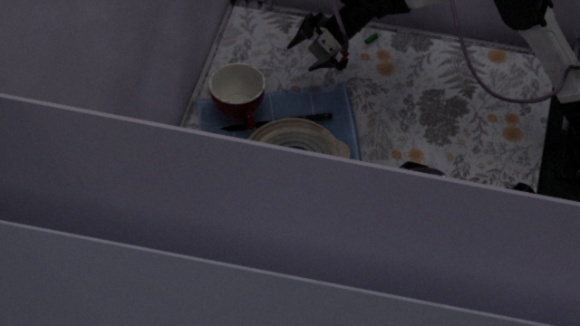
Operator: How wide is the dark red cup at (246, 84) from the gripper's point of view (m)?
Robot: 0.11m
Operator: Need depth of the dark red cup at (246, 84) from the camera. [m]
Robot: 2.61m
